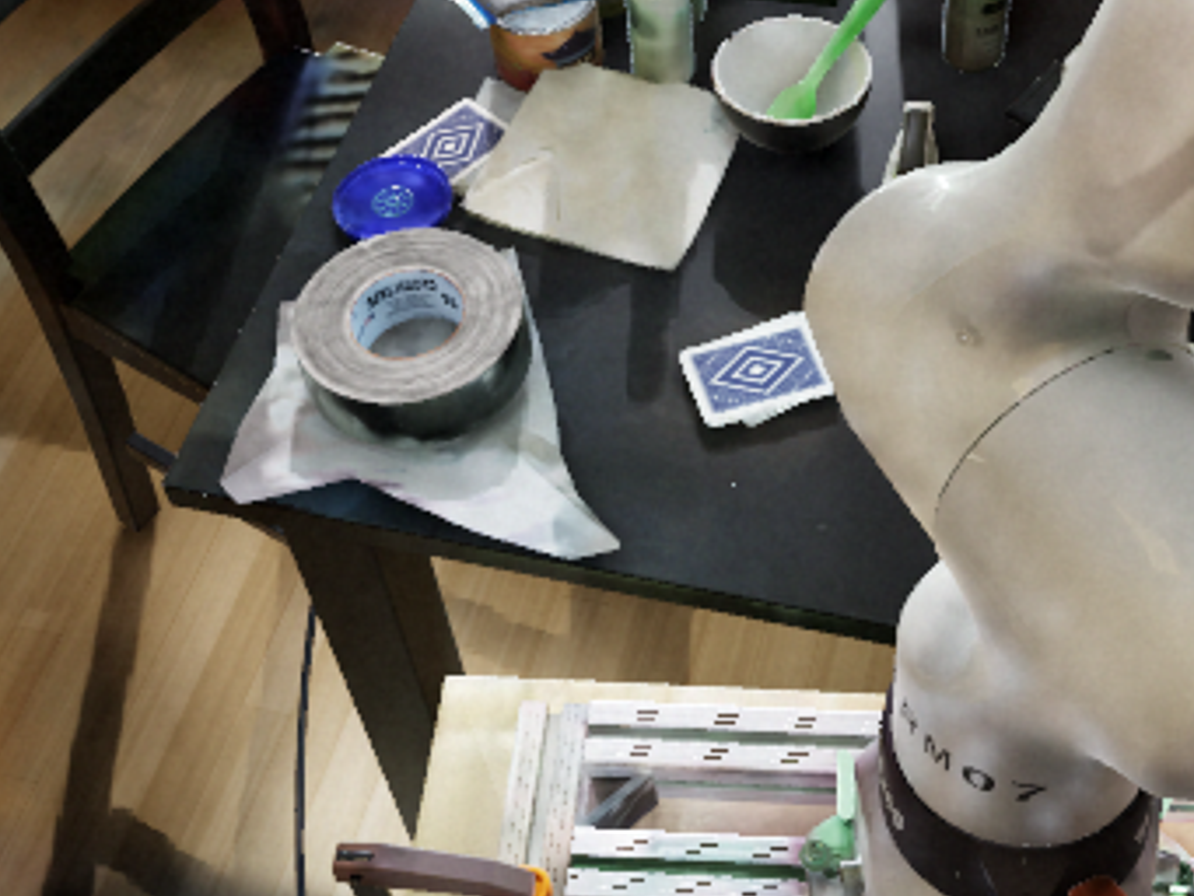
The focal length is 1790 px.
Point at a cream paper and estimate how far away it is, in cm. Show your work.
Pixel: (653, 180)
Opposite edges: (504, 132), (714, 188)
Size in pixels = √((714 − 504)² + (188 − 132)²) = 217 px
Real size ≈ 16.4 cm
Depth = focal length × real size ÷ size in pixels = 1790 × 16.4 ÷ 217 = 135.3 cm
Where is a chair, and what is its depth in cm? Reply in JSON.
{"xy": [218, 257], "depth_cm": 169.4}
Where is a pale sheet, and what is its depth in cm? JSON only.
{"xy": [295, 453], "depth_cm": 117.2}
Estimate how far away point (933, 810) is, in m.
0.750
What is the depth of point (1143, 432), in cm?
55.6
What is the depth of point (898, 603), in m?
1.082
